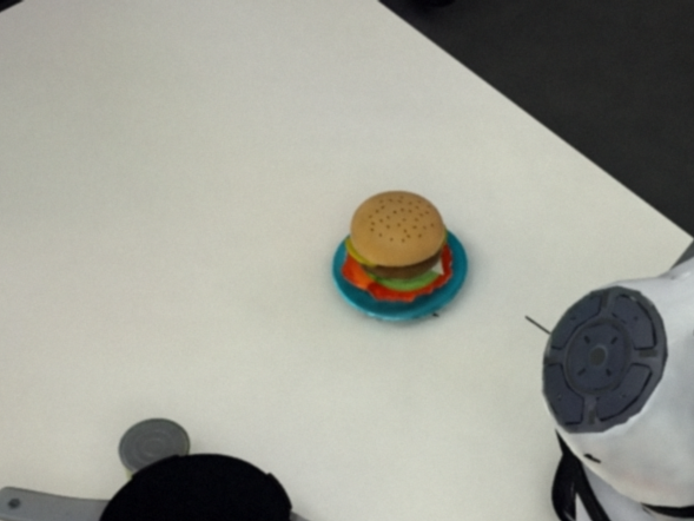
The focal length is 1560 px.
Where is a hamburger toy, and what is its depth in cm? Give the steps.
Location: (408, 263)
Opposite edges: (397, 190), (397, 300)
Apparent span = 300 − 190 = 110 px
Actual span ≈ 7.8 cm
Distance = focal length × actual span ÷ apparent span = 1560 × 7.8 ÷ 110 = 110.6 cm
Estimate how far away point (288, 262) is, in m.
1.151
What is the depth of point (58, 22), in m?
1.286
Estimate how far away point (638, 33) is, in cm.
249.8
